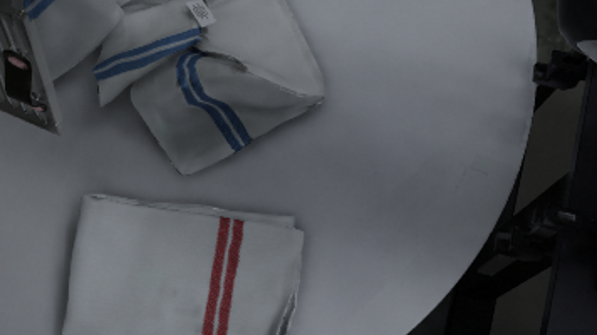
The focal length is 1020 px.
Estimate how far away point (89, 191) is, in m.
1.09
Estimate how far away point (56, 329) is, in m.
1.04
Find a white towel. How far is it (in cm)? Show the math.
Pixel: (166, 34)
Opposite edges: (131, 102), (296, 22)
Size in pixels = sqrt((296 - 131)**2 + (102 - 22)**2) = 183 px
True size ~ 21.1 cm
Distance = focal length * true size / size in pixels = 1020 * 21.1 / 183 = 117.6 cm
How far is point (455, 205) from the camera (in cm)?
110.0
